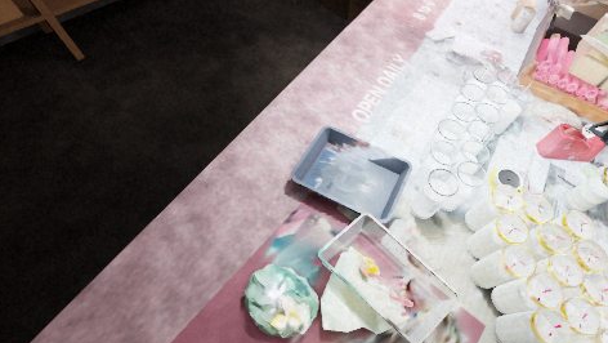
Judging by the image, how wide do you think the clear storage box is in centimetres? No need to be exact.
17 centimetres
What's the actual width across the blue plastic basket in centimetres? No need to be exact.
30 centimetres
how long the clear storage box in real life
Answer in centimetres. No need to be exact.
31 centimetres
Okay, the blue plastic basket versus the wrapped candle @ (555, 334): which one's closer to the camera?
the wrapped candle
